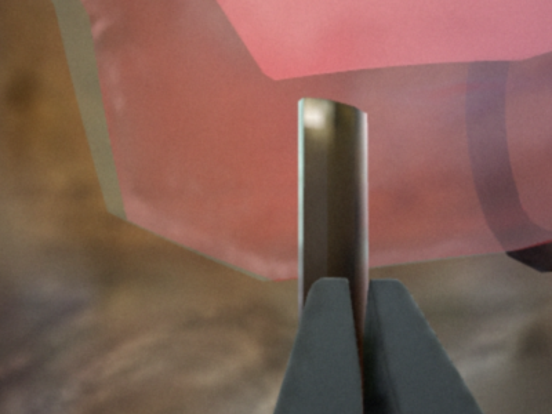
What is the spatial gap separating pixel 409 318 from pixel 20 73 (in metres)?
0.13

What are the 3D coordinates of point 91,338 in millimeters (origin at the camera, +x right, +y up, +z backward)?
(-37, -26, -201)

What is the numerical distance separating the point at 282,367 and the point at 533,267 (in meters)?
0.05

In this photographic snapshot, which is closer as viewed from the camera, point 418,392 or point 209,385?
point 418,392

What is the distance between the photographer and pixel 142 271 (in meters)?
0.20

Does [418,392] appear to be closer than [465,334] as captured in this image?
Yes

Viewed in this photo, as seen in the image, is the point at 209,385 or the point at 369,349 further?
the point at 209,385

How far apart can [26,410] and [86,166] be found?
0.05 m

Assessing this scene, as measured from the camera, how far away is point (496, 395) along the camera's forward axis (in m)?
0.20

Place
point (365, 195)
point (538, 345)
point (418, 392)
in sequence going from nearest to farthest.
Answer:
point (418, 392) → point (365, 195) → point (538, 345)

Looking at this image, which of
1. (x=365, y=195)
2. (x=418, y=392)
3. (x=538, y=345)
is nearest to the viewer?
(x=418, y=392)

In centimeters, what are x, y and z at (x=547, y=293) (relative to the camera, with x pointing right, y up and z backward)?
(5.3, -1.7, -19.5)

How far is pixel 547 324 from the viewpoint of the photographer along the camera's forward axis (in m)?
0.20

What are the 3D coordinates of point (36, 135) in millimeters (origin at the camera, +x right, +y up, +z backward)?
(-47, 14, -198)

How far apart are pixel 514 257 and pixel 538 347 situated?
21 mm

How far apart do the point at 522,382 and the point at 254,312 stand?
0.05 metres

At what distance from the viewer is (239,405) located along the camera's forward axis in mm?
200

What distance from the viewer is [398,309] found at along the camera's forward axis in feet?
0.30

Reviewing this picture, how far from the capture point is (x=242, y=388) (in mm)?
200

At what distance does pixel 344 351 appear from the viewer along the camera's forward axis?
0.275 ft

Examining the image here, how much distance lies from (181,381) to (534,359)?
0.229 ft

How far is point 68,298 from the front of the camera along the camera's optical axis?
200 mm

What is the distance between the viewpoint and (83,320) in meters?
0.20
